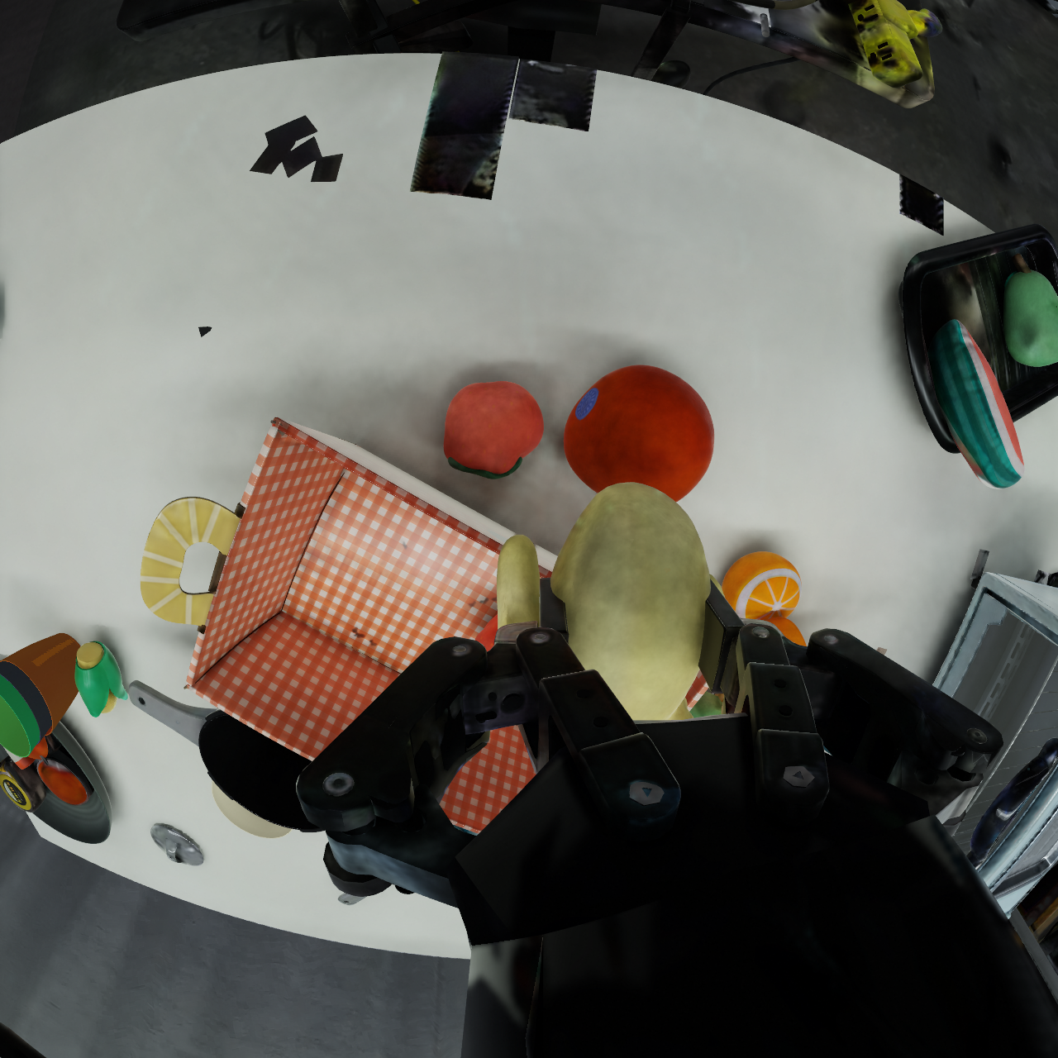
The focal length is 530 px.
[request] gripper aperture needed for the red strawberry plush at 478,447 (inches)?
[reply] 2.2 in
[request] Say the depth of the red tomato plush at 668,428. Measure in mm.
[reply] 246 mm
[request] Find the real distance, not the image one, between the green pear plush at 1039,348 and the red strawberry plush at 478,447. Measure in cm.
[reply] 45.4 cm
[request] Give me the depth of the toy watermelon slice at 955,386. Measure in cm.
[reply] 27.4 cm
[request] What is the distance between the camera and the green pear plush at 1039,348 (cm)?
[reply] 26.7 cm
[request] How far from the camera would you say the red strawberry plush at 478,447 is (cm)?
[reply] 28.1 cm
